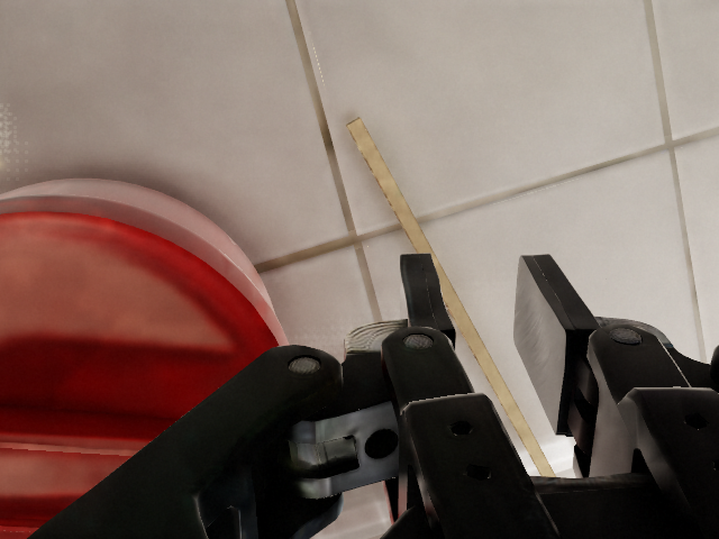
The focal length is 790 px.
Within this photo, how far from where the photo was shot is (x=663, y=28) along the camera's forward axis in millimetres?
257

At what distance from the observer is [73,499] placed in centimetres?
18.2

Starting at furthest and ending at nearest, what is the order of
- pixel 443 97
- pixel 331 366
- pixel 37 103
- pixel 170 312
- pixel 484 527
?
pixel 443 97 → pixel 37 103 → pixel 170 312 → pixel 331 366 → pixel 484 527

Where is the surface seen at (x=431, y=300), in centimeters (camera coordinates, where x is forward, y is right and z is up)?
(14.7, 1.3, -0.6)

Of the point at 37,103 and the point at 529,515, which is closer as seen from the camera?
the point at 529,515

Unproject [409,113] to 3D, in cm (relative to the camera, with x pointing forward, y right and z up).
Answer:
(24.7, 1.6, 4.9)

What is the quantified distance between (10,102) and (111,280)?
0.077 meters

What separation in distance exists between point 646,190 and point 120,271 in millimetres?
177

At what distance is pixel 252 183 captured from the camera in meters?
0.243

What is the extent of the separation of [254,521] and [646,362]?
0.205 feet

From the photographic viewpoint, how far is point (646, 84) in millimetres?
260

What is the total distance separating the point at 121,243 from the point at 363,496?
138 millimetres

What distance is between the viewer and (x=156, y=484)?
0.094 meters

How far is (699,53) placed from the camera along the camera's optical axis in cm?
26.1

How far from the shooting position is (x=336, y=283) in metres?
0.256

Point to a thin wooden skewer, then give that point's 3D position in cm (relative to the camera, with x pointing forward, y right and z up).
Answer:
(467, 329), at (26.4, 3.6, -2.0)

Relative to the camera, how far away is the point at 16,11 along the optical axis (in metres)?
0.221

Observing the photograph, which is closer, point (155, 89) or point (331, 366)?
point (331, 366)
